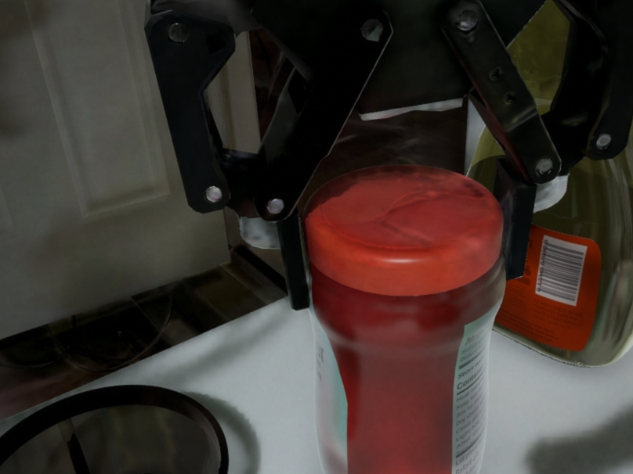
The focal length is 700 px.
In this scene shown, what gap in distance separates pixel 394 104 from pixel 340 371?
9.3 cm

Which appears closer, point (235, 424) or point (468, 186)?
point (468, 186)

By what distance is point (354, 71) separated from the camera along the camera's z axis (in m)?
0.18

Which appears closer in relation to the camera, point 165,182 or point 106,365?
point 165,182

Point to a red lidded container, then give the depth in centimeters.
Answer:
(403, 414), 23.3 centimeters

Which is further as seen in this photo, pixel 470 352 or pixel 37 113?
pixel 37 113

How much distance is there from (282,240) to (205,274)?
1559 mm

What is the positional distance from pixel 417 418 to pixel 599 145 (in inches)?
4.14

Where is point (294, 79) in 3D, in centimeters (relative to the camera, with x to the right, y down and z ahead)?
(-0.7, -4.8, 21.2)

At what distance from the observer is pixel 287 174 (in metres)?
0.20

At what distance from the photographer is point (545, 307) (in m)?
0.33

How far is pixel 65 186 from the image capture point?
149.8 cm

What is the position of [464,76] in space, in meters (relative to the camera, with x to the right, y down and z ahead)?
(0.042, -0.045, 0.196)

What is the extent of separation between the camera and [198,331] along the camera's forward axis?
1763 millimetres

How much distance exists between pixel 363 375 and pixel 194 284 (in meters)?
1.52

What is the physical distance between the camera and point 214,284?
1712mm

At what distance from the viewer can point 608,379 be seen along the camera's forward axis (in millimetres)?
332

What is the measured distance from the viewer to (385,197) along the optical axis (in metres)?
0.23
